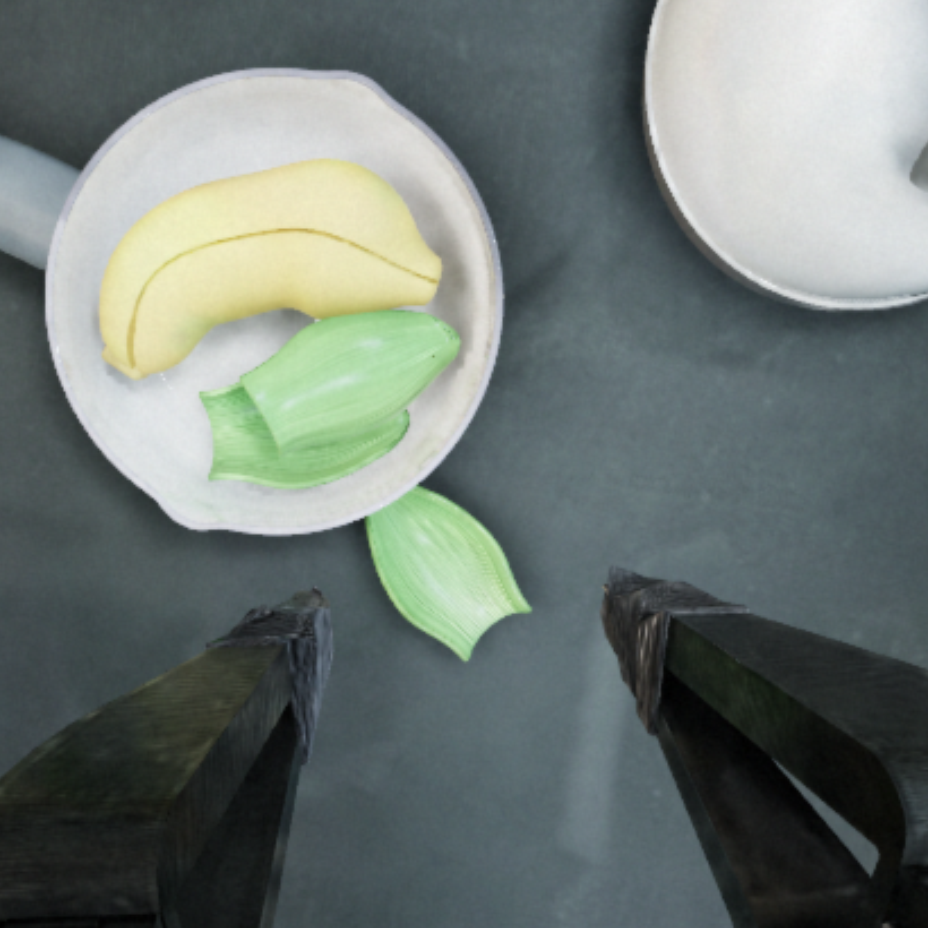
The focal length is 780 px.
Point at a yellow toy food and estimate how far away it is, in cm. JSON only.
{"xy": [308, 252], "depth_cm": 18.3}
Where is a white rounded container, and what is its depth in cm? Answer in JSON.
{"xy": [838, 66], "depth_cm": 16.1}
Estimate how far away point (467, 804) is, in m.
0.247
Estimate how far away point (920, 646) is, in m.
0.245
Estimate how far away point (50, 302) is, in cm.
19.3
